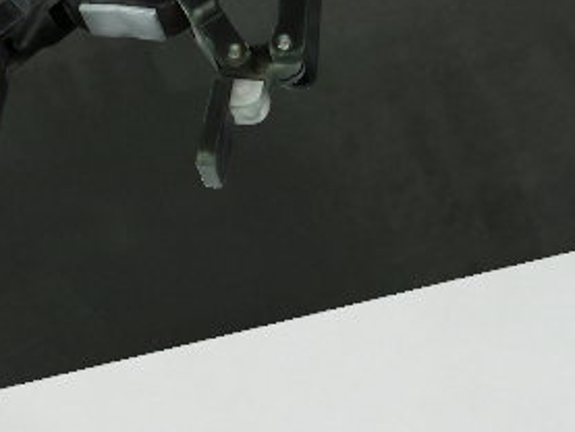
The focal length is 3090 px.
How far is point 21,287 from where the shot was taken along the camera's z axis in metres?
2.04

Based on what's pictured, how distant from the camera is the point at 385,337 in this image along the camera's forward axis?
3.983ft

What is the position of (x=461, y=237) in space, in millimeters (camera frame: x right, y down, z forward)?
(114, 14, 2017)

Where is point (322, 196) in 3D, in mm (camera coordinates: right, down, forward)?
(23, -13, 2051)

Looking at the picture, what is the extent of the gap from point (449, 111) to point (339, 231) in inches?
4.75

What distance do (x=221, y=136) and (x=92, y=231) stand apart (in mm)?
920

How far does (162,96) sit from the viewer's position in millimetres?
2120

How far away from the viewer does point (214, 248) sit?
2.04 meters

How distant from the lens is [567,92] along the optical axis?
2.08 meters

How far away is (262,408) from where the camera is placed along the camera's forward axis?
1201 mm

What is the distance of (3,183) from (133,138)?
0.09 metres

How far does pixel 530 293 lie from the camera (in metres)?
1.22

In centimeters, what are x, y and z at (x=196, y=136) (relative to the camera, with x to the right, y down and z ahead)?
(-6.2, -5.4, 209.5)

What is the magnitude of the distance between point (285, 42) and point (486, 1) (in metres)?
0.99

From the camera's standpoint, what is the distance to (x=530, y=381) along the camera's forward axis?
119.3 cm

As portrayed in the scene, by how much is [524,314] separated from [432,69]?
2.962 ft

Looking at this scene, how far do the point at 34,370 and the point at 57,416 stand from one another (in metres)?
0.79

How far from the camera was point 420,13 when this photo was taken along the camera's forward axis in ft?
7.01
